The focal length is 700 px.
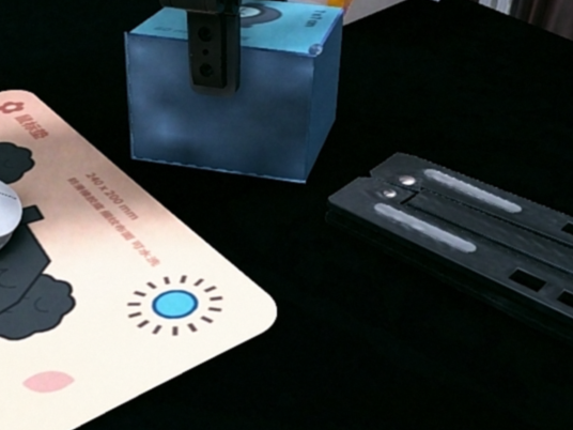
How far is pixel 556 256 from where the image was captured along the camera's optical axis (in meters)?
0.272

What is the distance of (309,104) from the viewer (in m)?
0.310

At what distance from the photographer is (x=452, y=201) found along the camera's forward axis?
30.2 cm

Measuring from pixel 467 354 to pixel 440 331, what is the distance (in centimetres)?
1.3

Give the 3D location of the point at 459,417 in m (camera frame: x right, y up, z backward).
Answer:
(0.053, -0.063, -0.220)

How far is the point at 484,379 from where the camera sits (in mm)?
234

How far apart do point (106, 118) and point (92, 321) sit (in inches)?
6.85

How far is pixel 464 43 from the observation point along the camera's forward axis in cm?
50.7

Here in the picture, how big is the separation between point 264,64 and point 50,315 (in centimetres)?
14.0

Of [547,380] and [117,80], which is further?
[117,80]

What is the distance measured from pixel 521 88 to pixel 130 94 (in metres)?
0.247

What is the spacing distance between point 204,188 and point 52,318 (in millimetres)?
106

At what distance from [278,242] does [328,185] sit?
5.3cm

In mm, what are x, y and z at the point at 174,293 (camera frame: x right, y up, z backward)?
(-42, -30, -261)

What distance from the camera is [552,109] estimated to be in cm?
41.5

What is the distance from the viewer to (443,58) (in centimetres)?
48.1

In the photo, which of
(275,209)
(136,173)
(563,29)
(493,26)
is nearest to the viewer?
(275,209)

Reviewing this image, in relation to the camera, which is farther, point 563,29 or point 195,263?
point 563,29

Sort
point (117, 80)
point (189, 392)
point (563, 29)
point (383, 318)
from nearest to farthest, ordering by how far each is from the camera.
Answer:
point (189, 392) < point (383, 318) < point (117, 80) < point (563, 29)

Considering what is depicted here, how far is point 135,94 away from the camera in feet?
1.080

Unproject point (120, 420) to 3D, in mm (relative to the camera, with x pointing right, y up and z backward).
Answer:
(-51, -63, -213)

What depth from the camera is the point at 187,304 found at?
0.842ft

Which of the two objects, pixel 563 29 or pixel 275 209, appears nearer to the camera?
pixel 275 209
